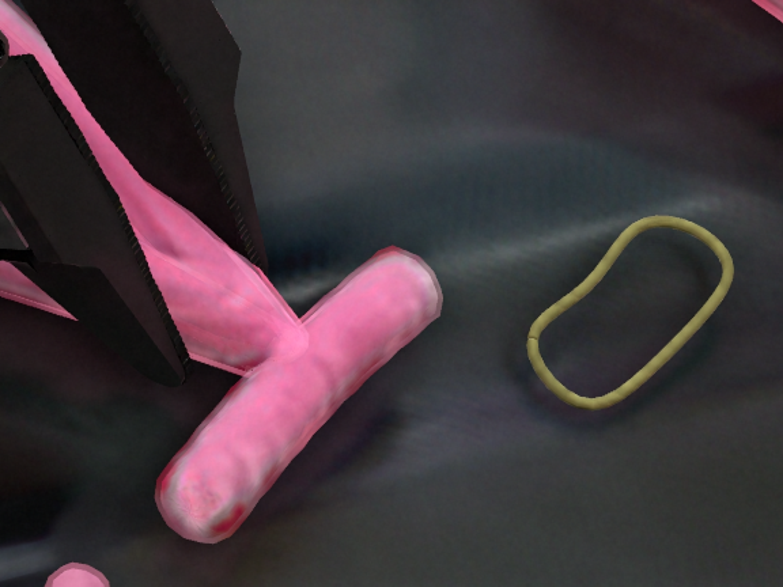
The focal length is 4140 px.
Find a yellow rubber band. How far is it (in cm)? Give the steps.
Location: (654, 366)
Endpoints: (591, 273), (674, 354)
Apparent size = sqrt((674 - 591)^2 + (354 - 273)^2) = 116 px
Real size ≈ 1.8 cm
Distance = focal length * real size / apparent size = 4140 * 1.8 / 116 = 64.2 cm
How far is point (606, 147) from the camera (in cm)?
62.6
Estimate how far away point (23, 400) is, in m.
0.588
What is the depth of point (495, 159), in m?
0.621
